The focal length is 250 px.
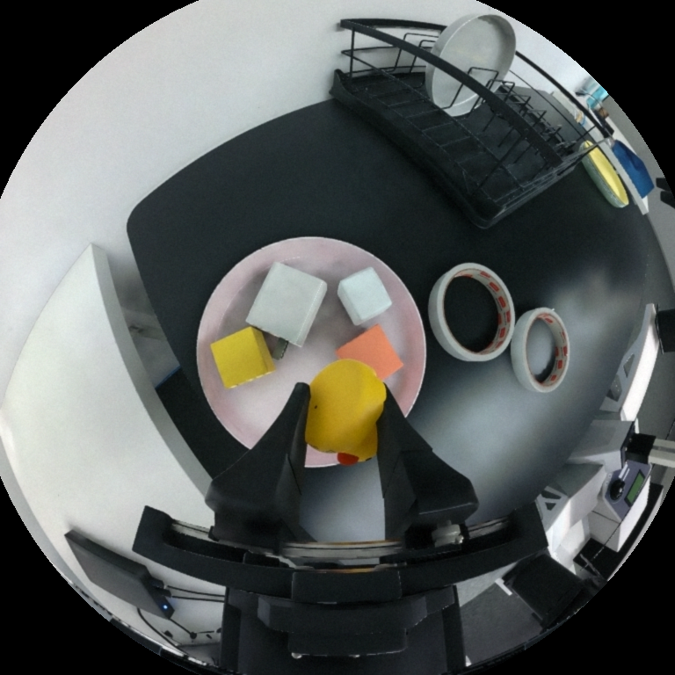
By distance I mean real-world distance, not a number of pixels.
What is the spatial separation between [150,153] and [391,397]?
0.352 metres

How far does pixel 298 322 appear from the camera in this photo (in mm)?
177

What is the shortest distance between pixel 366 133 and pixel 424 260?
0.182 m

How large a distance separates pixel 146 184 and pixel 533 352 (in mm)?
512

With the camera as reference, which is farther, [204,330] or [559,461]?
[559,461]

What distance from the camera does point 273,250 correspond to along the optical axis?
19.7 centimetres

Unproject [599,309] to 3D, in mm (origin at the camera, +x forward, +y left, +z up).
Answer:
(237, -410, 43)

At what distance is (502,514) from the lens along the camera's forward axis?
0.203 meters

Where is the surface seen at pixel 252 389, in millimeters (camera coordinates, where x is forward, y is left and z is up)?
(199, 71, -44)

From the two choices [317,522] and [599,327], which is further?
[599,327]

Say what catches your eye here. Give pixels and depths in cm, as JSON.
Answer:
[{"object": "yellow rubber duck", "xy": [339, 407], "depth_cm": 10.4}, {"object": "white cube", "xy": [360, 302], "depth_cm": 17.5}, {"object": "black dish rack", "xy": [548, 156], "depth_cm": 10.9}, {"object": "tape roll", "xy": [452, 348], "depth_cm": 19.9}, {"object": "yellow cube", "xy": [241, 358], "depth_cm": 16.6}]

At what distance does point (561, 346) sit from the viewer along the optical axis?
0.702ft

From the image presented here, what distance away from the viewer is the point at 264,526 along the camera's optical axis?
6.0 centimetres

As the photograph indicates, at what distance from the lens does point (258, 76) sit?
6.72 inches

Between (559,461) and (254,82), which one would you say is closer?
(254,82)

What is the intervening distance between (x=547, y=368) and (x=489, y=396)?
9.8cm

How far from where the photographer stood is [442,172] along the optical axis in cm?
21.6

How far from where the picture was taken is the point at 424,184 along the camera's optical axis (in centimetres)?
23.0
